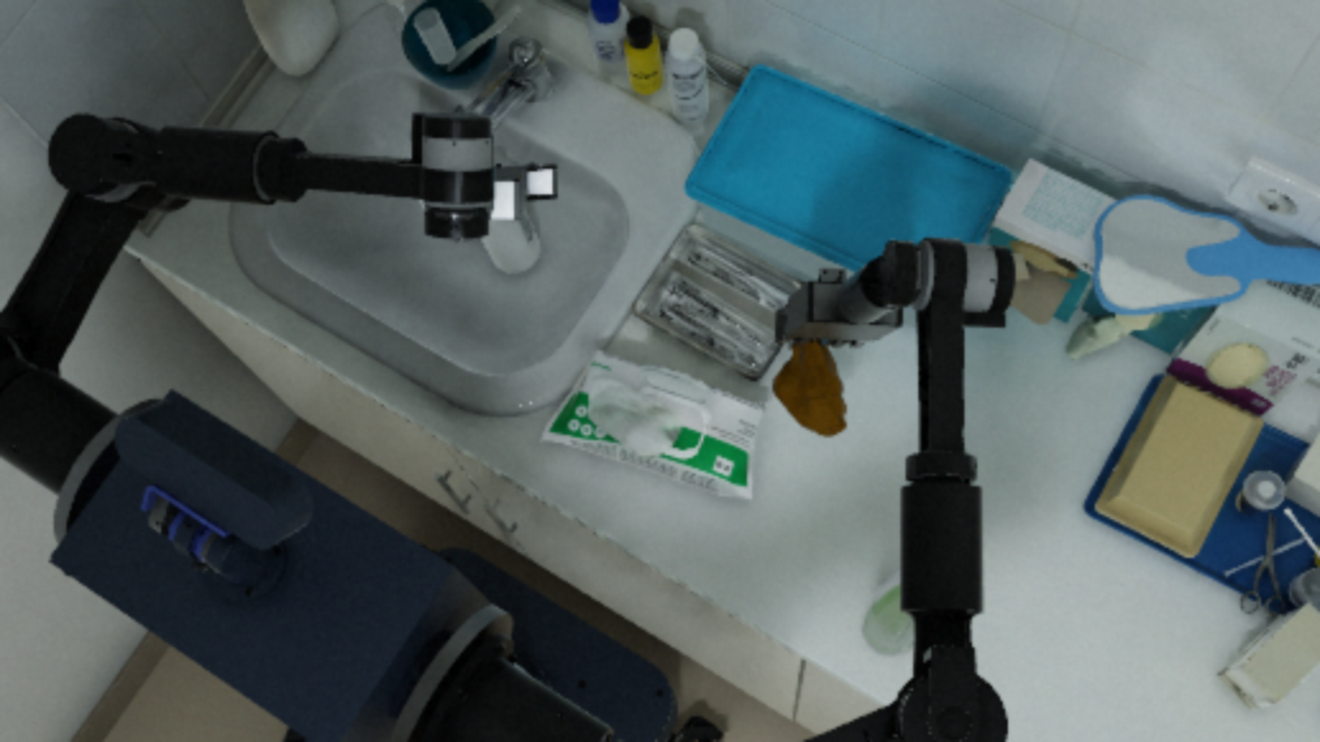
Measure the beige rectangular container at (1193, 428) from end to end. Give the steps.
Actual size ≈ 17.6 cm
Edge pixels: (1143, 534), (1215, 397)
Apparent size = √((1215 - 1143)² + (534 - 397)²) = 155 px
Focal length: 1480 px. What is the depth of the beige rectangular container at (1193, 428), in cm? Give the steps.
Depth = focal length · actual size / apparent size = 1480 · 17.6 / 155 = 168.1 cm
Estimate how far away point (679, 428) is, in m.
1.729
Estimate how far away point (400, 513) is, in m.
2.756
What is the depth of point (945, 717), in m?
1.068
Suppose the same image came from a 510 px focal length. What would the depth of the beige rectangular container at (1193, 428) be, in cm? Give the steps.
Depth = focal length · actual size / apparent size = 510 · 17.6 / 155 = 57.9 cm
